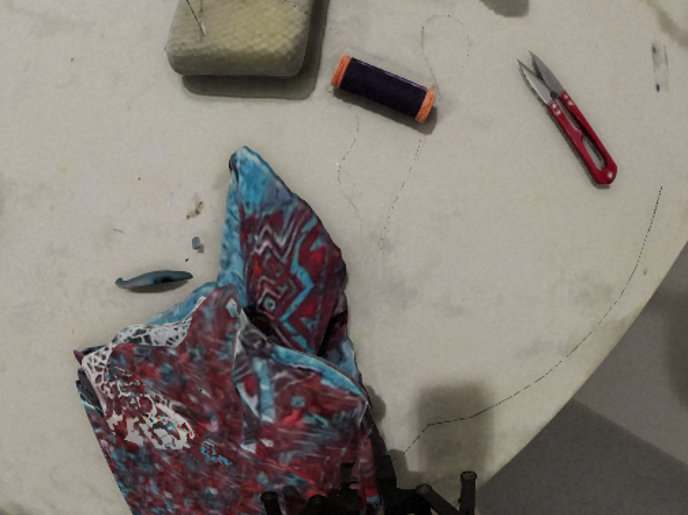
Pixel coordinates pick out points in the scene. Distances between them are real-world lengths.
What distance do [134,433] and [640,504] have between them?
31.4cm

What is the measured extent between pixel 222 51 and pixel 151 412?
0.190 meters

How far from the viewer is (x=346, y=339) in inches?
8.74

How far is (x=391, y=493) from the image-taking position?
0.152 metres

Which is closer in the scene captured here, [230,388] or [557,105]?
[230,388]

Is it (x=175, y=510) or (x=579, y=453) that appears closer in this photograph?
(x=175, y=510)

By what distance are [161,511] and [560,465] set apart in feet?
0.954

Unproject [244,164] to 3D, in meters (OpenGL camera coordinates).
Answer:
(-0.054, 0.050, -0.211)

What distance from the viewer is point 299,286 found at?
20.5cm

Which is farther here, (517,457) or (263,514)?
(517,457)

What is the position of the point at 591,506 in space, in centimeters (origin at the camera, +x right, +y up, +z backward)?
(17.0, -17.3, -20.6)

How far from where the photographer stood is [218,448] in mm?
181

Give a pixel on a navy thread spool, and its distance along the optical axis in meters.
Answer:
[372, 76], 0.205 meters

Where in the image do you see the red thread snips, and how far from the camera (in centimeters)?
(568,108), 22.7 centimeters

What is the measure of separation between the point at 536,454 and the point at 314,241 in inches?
10.46

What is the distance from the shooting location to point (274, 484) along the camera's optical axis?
17.6 centimetres

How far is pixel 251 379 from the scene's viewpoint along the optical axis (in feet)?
0.559

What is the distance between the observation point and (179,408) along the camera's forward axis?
18.0cm

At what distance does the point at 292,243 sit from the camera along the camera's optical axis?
0.680ft
